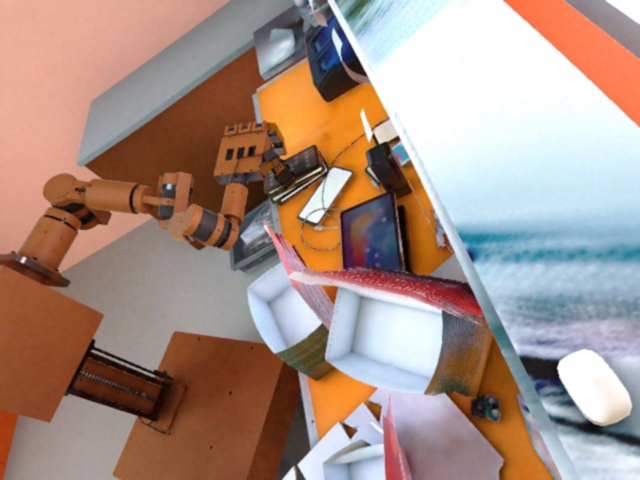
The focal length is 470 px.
* **distance from camera to the black phone at 312,157:** 1235 mm
* **distance from camera to the white rounded block at 600,394:** 390 mm
* **distance from camera to the box at 290,311:** 956 mm
* **distance from camera to the point at 319,114:** 1412 mm
* **distance from camera to the black power bank at 385,170:** 1013 mm
* **distance from camera to the point at 589,304:** 460 mm
